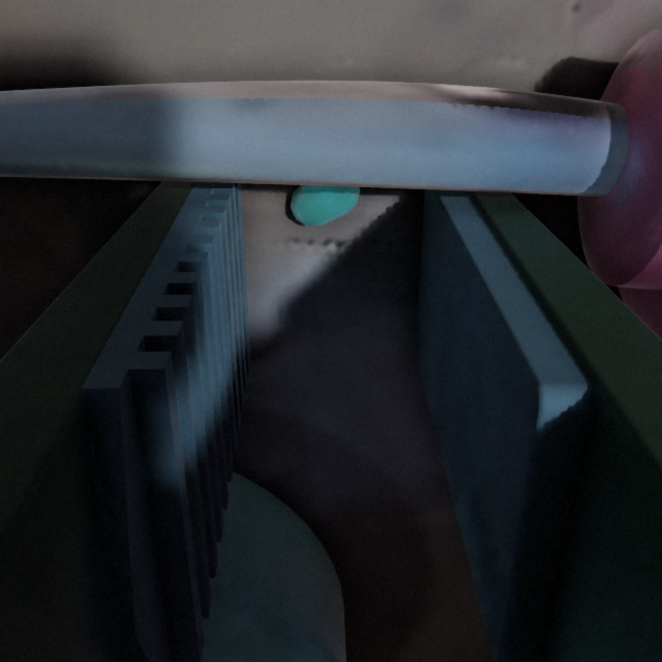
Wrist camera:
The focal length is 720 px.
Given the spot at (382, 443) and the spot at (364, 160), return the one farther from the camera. The spot at (382, 443)
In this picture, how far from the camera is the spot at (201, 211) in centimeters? 6.5 cm
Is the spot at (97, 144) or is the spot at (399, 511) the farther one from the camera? The spot at (399, 511)
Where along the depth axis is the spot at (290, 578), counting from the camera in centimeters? 8.9 cm
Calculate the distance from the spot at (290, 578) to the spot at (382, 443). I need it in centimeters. 2.1 cm
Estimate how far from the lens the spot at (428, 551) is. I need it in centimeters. 10.4 cm
